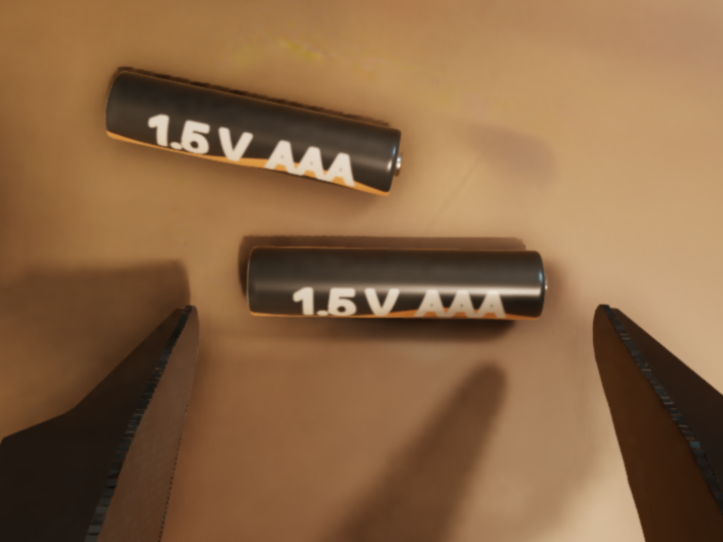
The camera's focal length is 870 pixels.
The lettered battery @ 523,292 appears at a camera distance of 12.6 centimetres.
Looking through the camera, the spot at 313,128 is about 12.5 centimetres away.
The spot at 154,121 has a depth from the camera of 12.5 centimetres.
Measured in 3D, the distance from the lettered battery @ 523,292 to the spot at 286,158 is 3.9 centimetres.
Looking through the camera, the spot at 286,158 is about 12.6 centimetres away.
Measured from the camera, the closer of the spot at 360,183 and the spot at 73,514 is the spot at 73,514.
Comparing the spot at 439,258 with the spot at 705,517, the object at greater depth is the spot at 439,258.
